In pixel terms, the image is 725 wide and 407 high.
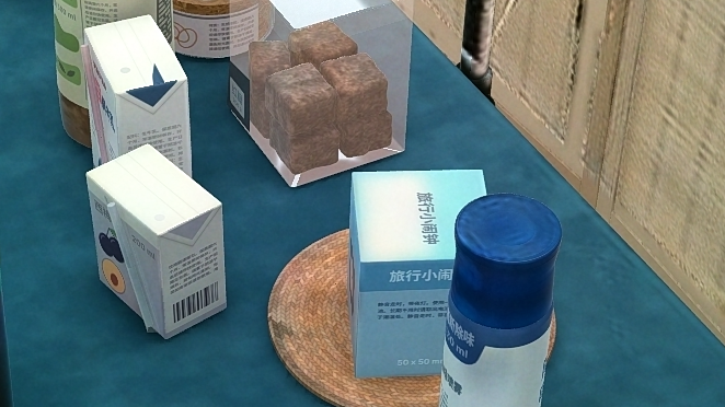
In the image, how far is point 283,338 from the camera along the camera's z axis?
3.771ft

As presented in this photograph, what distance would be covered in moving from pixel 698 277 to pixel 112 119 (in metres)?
1.069

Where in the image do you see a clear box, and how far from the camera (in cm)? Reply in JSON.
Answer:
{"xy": [343, 91], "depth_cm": 122.0}

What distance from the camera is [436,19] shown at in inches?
95.42

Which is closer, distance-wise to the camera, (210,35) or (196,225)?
(196,225)

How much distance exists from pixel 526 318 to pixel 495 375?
0.119 ft

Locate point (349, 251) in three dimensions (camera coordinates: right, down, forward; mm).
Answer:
(-7, 25, 1149)

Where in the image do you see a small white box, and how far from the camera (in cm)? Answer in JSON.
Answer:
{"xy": [162, 214], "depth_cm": 110.3}

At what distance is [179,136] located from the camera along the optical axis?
1179 mm

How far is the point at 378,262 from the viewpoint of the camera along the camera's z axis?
1074mm

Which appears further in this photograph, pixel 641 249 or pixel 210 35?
pixel 641 249

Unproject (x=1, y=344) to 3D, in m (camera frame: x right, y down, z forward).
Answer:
(-0.174, 0.068, 1.037)

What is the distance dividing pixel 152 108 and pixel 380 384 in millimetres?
193

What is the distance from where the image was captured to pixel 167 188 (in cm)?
111.9

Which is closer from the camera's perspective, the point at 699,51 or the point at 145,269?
the point at 145,269

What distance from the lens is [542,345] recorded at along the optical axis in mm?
1008

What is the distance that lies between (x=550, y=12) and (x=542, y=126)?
0.472 feet

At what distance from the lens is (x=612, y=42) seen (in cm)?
213.6

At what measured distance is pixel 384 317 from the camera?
110.0 cm
